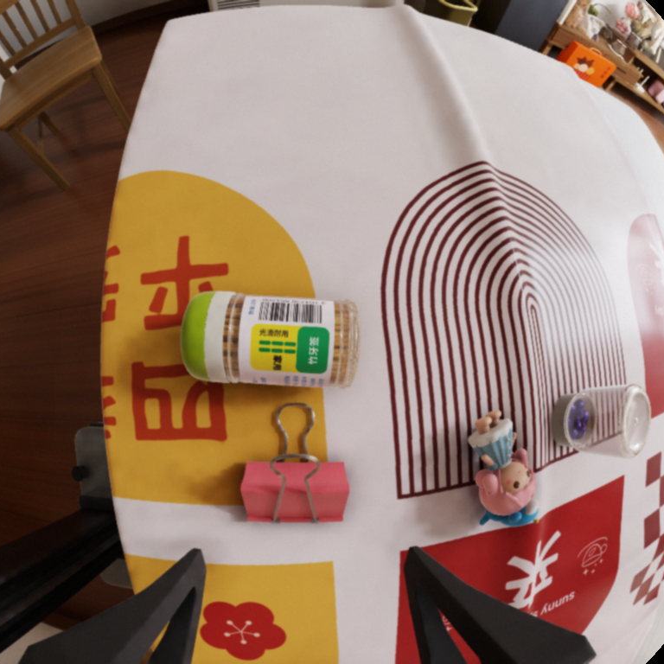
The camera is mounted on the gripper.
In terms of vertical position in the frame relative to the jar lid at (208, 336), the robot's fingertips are further down.
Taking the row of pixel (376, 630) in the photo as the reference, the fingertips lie above it.
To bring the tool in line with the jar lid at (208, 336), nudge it left.
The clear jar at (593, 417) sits 7 inches from the gripper's fingertips.
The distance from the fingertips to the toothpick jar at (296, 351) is 3 inches.
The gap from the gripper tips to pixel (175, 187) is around 9 inches.
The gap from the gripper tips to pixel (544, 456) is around 6 inches.
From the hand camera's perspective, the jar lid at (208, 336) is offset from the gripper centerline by 3 inches up.
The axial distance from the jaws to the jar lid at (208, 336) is 2 inches.
